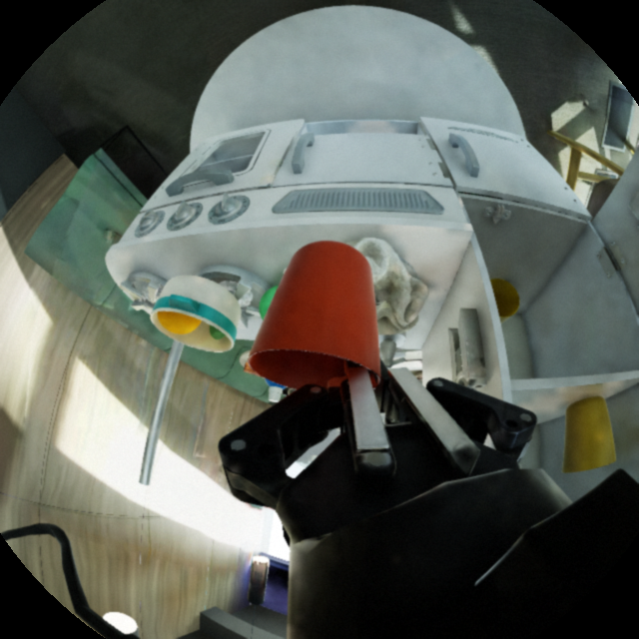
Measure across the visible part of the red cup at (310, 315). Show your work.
Real span ≈ 6.1 cm
Endpoints: (265, 315), (376, 315)
Apparent span = 376 - 265 = 111 px
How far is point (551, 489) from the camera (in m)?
0.03
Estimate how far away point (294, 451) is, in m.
0.10
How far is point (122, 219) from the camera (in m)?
1.24
